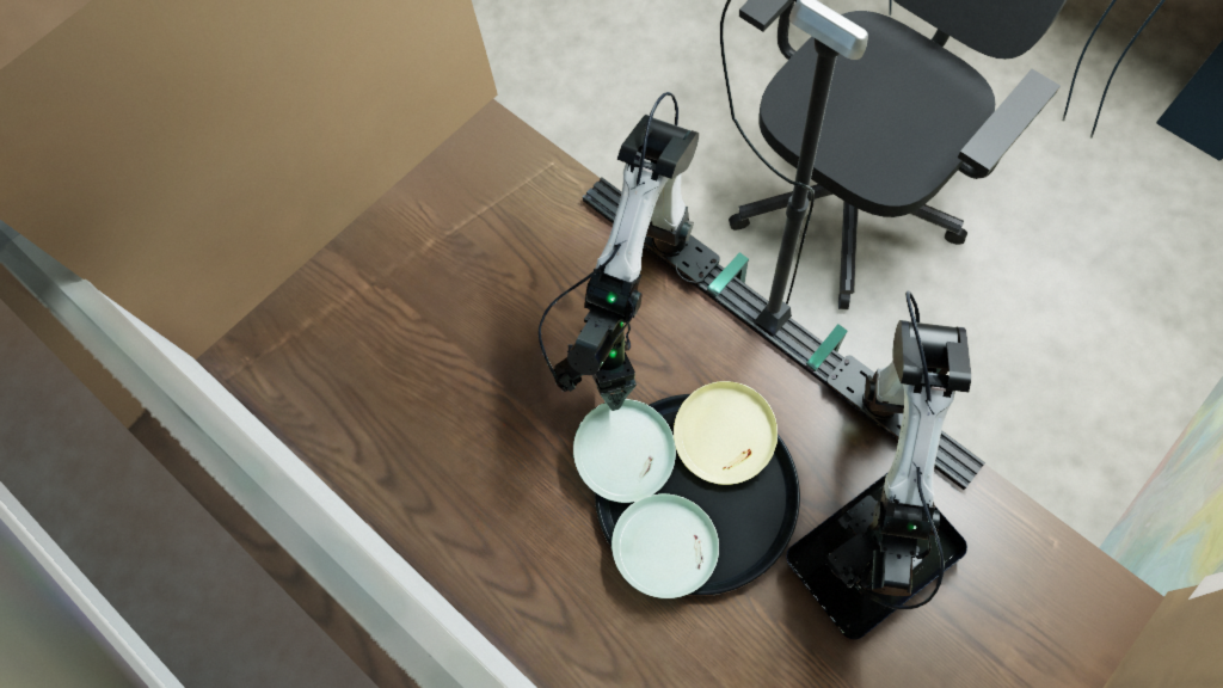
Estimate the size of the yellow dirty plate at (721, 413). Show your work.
Real span ~ 18.5 cm
Edges: (689, 396), (762, 469)
Apparent span = sqrt((762 - 689)**2 + (469 - 396)**2) = 103 px
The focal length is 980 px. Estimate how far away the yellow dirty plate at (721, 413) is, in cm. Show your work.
Depth = focal length * real span / apparent span = 980 * 18.5 / 103 = 176.0 cm
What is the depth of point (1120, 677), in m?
1.56
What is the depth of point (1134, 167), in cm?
273.5
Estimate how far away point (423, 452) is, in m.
1.82
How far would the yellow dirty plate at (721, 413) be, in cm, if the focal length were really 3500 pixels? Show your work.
Depth = focal length * real span / apparent span = 3500 * 18.5 / 103 = 628.6 cm
